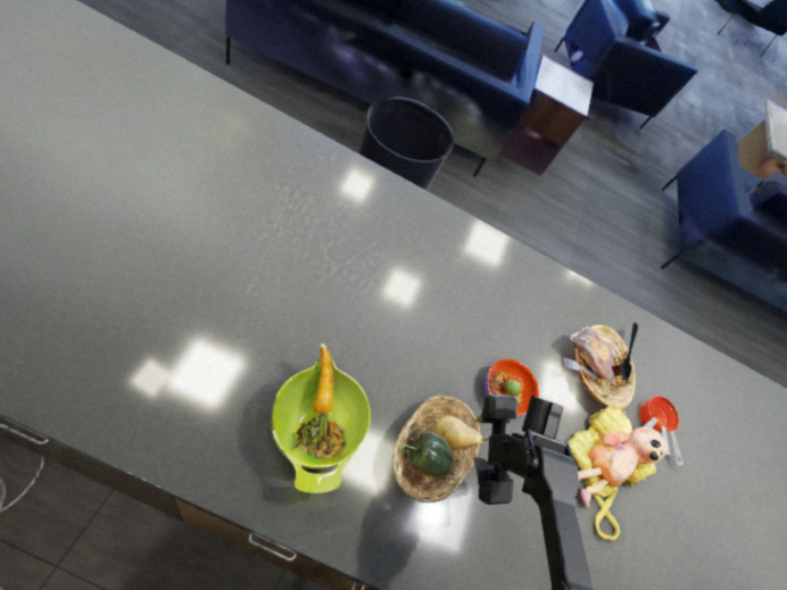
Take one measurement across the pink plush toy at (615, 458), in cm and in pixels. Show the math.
Physical span ≈ 19.6 cm
Edge pixels: (585, 478), (657, 431)
Apparent span = √((657 − 585)² + (478 − 431)²) = 86 px
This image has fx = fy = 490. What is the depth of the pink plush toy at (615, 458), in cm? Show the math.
Depth = focal length × physical span / apparent span = 490 × 19.6 / 86 = 111.7 cm
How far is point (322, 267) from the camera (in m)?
1.206
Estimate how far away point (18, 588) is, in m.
1.375
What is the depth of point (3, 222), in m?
1.001
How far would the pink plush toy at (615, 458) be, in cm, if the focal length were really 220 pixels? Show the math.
Depth = focal length × physical span / apparent span = 220 × 19.6 / 86 = 50.1 cm
